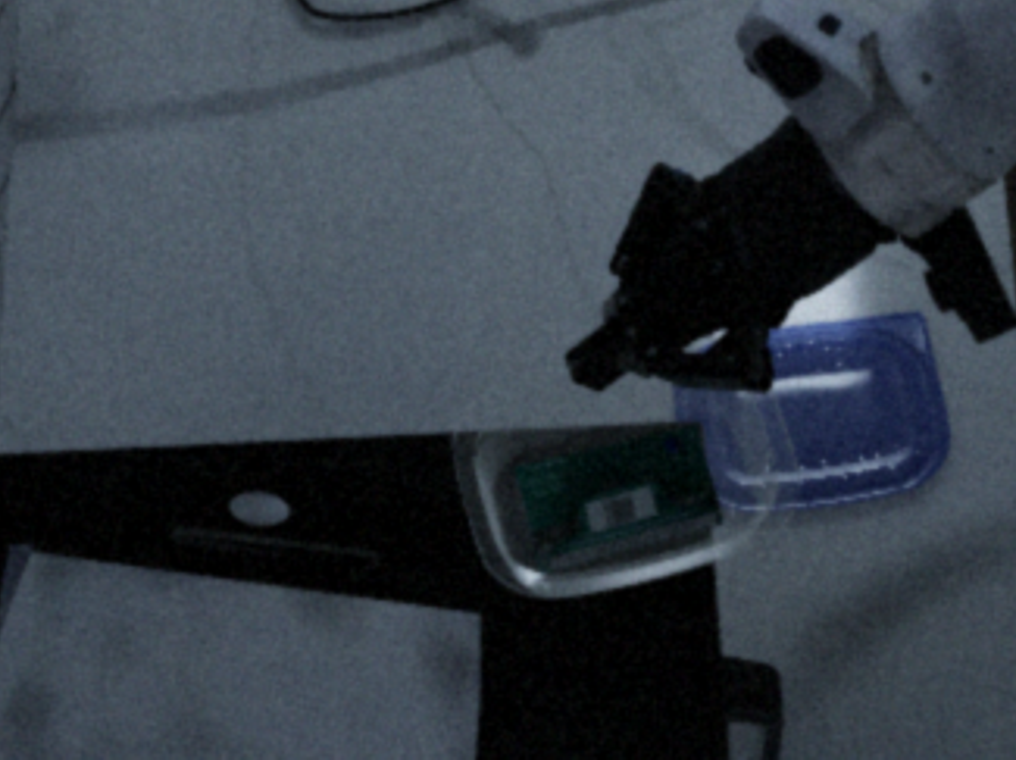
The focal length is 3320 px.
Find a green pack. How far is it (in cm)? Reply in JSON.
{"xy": [554, 495], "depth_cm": 162.7}
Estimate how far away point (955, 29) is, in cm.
145.8
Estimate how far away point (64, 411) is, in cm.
207.4
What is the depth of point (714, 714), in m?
1.60
